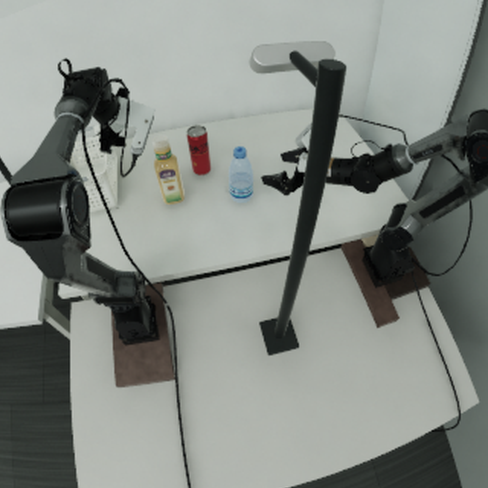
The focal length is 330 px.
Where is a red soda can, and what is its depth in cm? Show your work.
Location: (199, 163)
Edge pixels: (195, 125), (202, 175)
Size in pixels = √((202 − 195)² + (175 − 125)²) = 50 px
True size ≈ 14.9 cm
Depth = focal length × true size ÷ size in pixels = 330 × 14.9 ÷ 50 = 98.3 cm
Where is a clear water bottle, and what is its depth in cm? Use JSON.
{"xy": [243, 191], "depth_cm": 83.4}
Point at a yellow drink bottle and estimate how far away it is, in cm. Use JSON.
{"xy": [173, 188], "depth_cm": 84.6}
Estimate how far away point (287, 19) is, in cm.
86.8
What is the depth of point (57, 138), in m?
0.360
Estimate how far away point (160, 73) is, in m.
0.955
